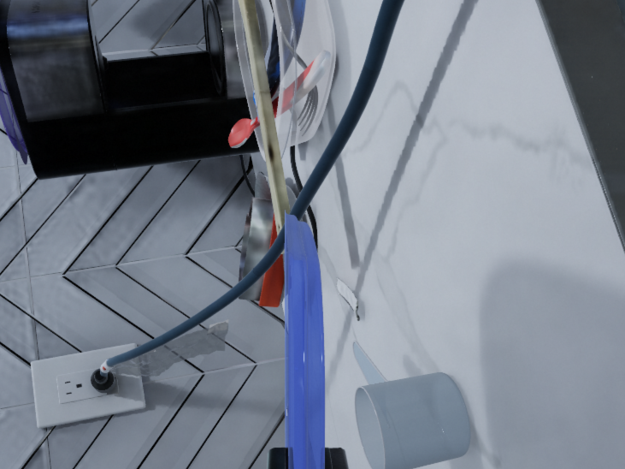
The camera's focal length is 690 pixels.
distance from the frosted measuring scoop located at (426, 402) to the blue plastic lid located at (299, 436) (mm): 203
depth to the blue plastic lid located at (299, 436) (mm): 157
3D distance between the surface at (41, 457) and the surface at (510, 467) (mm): 601
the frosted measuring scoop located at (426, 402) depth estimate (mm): 347
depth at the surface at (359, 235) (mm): 493
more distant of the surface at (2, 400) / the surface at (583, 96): surface at (2, 400)
